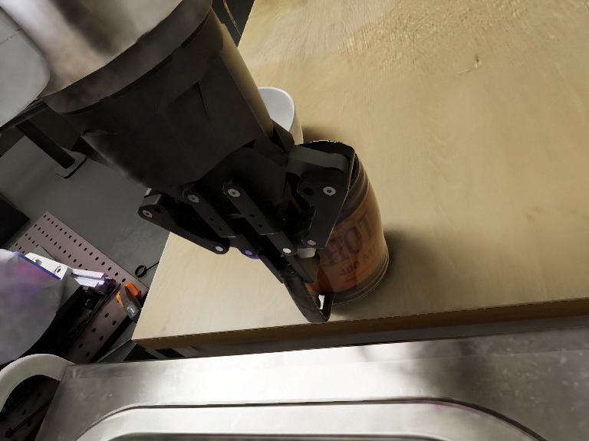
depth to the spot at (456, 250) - 33.2 cm
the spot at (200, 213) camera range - 21.9 cm
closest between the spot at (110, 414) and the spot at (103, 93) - the spot at (103, 93)
